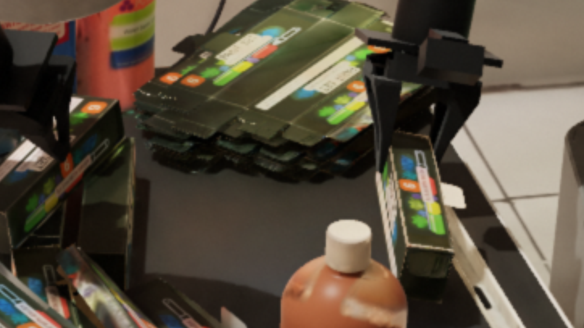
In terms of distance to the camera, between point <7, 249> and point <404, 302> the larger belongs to point <7, 249>.
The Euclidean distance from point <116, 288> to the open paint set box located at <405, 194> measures 0.23 m.
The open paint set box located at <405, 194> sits 1.77 m from the camera.
